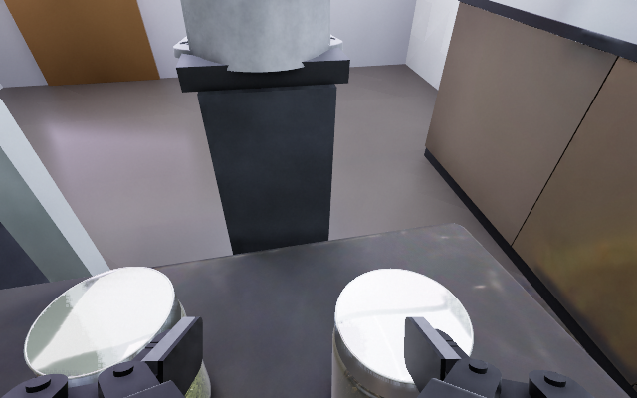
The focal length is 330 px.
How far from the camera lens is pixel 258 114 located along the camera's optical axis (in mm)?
342

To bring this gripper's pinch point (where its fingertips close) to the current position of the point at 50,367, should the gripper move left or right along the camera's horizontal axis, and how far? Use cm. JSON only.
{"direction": "left", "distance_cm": 13.0}

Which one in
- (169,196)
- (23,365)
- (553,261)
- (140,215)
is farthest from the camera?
(169,196)

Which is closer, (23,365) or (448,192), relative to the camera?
(23,365)

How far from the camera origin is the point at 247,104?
0.333m

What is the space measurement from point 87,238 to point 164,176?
68.4 cm

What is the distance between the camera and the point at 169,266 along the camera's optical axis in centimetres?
38.7

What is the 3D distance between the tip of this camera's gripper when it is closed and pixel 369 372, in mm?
48

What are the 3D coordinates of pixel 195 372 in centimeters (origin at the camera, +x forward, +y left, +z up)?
(12.8, 4.8, -6.8)

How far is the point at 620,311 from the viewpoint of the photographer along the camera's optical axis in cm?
93.0

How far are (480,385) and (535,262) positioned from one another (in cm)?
137.4

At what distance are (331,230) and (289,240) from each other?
102.9 cm

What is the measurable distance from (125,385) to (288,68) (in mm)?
295

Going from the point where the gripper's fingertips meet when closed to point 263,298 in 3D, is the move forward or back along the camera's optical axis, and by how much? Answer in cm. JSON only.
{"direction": "forward", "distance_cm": 20.1}

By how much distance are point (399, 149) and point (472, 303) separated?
1.782m

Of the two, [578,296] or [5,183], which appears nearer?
[5,183]

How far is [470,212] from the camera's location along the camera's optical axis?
159.2 centimetres

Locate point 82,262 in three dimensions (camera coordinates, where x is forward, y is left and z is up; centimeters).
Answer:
(111.9, 81.2, -21.7)

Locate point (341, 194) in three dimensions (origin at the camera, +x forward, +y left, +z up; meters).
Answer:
(1.689, -0.121, 0.023)

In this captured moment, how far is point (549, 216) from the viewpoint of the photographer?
1.126m

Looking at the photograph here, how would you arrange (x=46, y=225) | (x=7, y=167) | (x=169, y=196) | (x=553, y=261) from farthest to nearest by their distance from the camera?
(x=169, y=196) → (x=553, y=261) → (x=46, y=225) → (x=7, y=167)

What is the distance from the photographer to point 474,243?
416 mm

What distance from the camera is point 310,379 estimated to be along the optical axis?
0.273m

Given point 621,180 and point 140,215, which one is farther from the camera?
point 140,215

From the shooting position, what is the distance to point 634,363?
0.911m

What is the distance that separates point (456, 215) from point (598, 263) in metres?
0.633

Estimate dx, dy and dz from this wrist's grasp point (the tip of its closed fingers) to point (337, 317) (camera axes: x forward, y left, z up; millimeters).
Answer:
(46, -17, -10)
